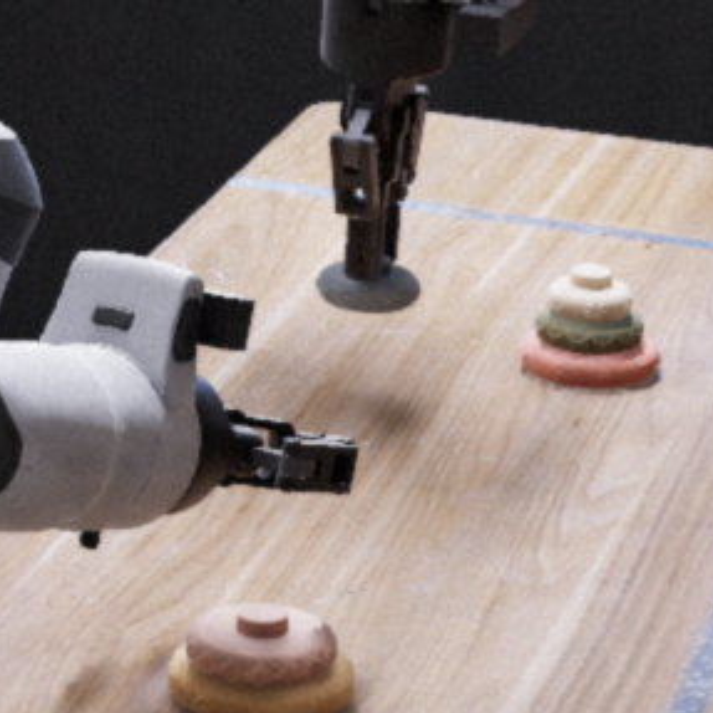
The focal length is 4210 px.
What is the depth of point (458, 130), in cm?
303.4
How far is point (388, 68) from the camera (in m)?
2.415
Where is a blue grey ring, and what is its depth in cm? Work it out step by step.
Location: (378, 296)
Endpoints: (316, 284), (419, 284)
Span in pixels = 419 - 316 = 103 px
Actual span ~ 6.1 cm
Depth = focal length * actual span / span in pixels = 4210 * 6.1 / 103 = 249.3 cm
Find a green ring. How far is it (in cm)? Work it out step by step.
Location: (597, 336)
Endpoints: (537, 329), (643, 332)
Span in pixels = sqrt((643 - 537)**2 + (332 - 329)**2) = 106 px
Actual span ~ 6.5 cm
Depth = focal length * actual span / span in pixels = 4210 * 6.5 / 106 = 258.2 cm
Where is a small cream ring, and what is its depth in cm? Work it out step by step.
Location: (580, 291)
Endpoints: (546, 293), (630, 293)
Span in pixels = 630 - 546 = 84 px
Actual span ~ 5.1 cm
Depth = focal length * actual span / span in pixels = 4210 * 5.1 / 84 = 255.6 cm
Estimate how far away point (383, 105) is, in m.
2.423
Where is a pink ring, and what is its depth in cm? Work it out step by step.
Location: (224, 634)
Endpoints: (186, 645), (337, 645)
Span in pixels = 337 - 186 = 151 px
Actual span ~ 7.5 cm
Depth = focal length * actual span / span in pixels = 4210 * 7.5 / 151 = 209.1 cm
